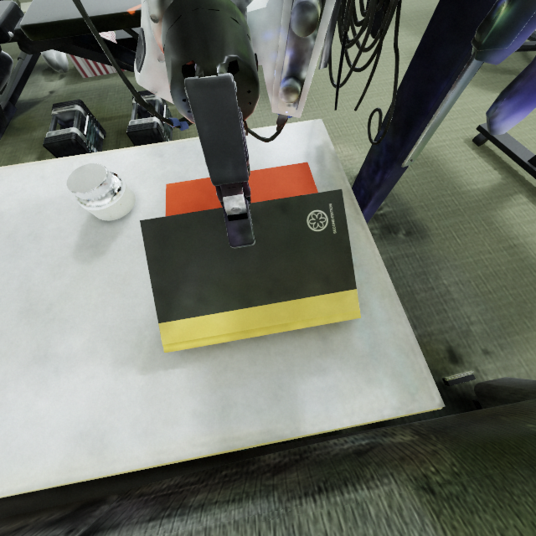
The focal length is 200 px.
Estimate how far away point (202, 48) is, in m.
0.138
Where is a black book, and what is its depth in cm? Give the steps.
Location: (193, 291)
Opposite edges: (151, 286), (351, 254)
Span in the image = √((351 − 151)² + (286 − 254)²) = 203 px
Actual span ≈ 24.0 cm
Distance = focal length × actual span / span in the image = 200 × 24.0 / 203 = 23.6 cm
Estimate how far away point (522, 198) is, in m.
0.885
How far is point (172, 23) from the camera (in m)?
0.144
